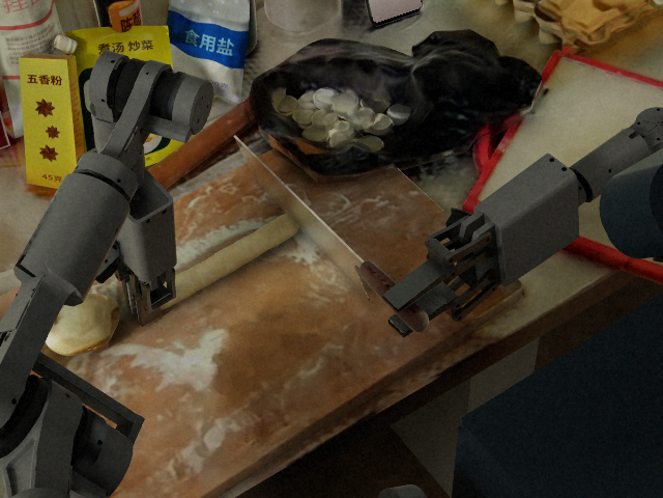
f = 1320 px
The scene depth at the cleaver near <275, 189> is 1.40 metres.
The black plastic bag near <452, 109> has a depth from the camera of 1.47 metres.
The point at <323, 209> is at a depth of 1.45 metres.
Weighing the yellow spice box near <48, 78> against the point at <117, 411> for camera distance, the nearer is the point at <117, 411>.
